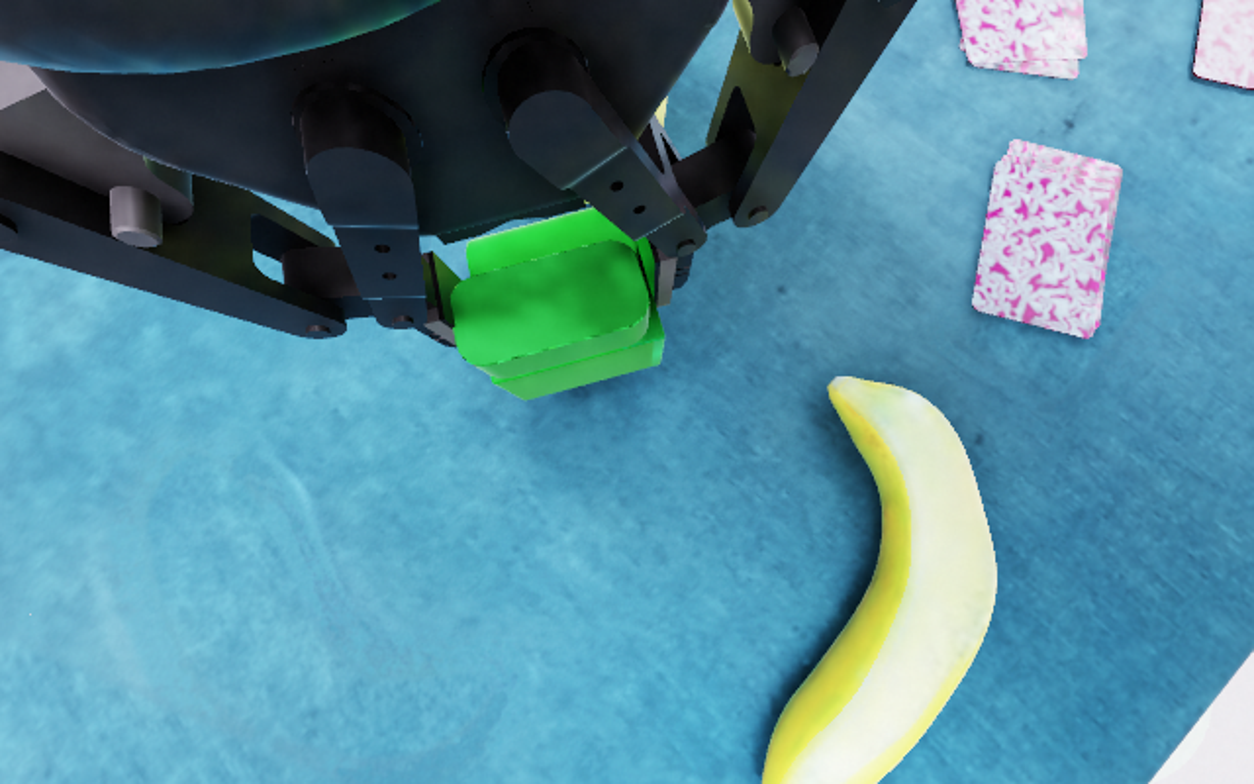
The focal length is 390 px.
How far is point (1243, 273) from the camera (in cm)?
19.6
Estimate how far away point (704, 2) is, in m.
0.050
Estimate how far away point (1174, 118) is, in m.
0.212
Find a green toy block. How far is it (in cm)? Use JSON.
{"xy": [549, 283], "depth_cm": 11.9}
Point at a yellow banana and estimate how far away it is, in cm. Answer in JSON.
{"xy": [888, 681], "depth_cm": 13.9}
